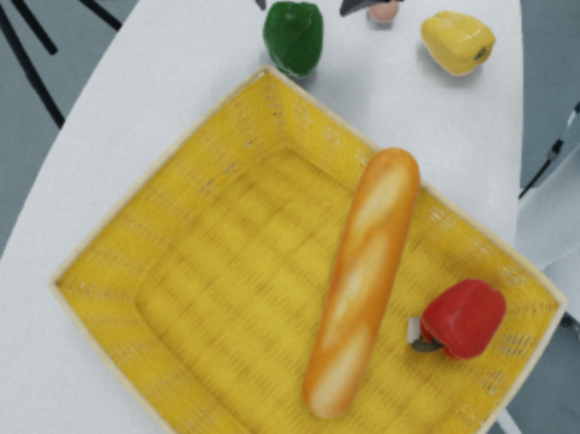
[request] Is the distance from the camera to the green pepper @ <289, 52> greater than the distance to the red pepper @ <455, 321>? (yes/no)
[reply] Yes
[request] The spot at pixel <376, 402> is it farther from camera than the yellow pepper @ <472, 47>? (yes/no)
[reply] No
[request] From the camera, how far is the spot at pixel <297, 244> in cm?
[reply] 45.6 centimeters or so.
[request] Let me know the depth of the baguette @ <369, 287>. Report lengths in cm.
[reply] It's about 37.2 centimeters away.
